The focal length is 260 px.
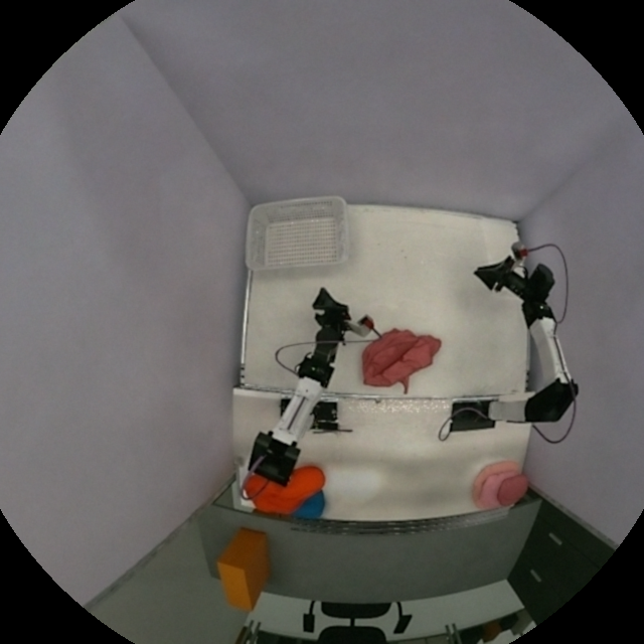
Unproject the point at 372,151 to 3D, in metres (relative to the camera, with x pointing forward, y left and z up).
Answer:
(0.634, -0.150, 0.504)

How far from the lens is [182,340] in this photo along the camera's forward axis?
23.24 inches

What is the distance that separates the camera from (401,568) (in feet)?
2.473

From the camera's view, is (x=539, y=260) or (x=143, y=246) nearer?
(x=143, y=246)

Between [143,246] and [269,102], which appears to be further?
[269,102]

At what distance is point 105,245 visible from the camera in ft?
1.062

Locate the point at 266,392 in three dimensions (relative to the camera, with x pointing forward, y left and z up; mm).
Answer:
(879, 199, -253)

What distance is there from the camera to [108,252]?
0.334m

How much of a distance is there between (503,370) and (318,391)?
0.731m

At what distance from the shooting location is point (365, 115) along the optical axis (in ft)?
1.618

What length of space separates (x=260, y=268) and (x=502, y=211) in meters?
1.003

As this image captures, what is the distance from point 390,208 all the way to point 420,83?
22.81 inches

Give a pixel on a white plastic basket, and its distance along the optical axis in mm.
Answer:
[338,206], 860 mm

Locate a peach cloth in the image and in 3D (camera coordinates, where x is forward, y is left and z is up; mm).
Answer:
[501, 466], at (720, -704, -566)

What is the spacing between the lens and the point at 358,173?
0.750 m

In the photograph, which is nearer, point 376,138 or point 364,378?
point 376,138

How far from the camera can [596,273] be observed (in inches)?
17.75

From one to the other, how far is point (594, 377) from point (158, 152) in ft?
4.313

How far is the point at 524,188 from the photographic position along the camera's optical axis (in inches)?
24.96
